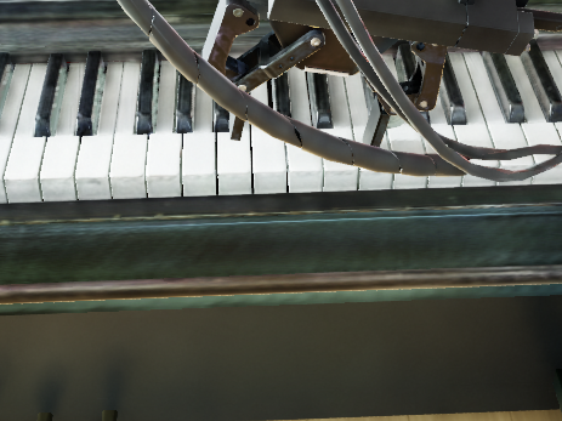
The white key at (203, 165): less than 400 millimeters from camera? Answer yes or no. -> No.
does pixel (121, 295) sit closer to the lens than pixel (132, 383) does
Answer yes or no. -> Yes.
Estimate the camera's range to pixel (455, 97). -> From the viewpoint of this photo, pixel (455, 97) is 788 millimeters away.
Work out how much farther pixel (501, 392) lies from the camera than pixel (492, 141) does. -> Relative to pixel (492, 141), pixel (501, 392) is further back by 718 millimeters.
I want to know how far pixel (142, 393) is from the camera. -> The z-distance from the camera to pixel (142, 393) is 1455 millimeters.
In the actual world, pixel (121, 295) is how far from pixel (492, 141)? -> distance from pixel (121, 295) to pixel (492, 141) is roughly 276 millimeters
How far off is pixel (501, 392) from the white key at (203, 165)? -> Going straight from the white key at (203, 165) to pixel (501, 392) covers 864 millimeters.
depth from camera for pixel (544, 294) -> The scene depth at pixel (544, 294) is 791 millimeters.
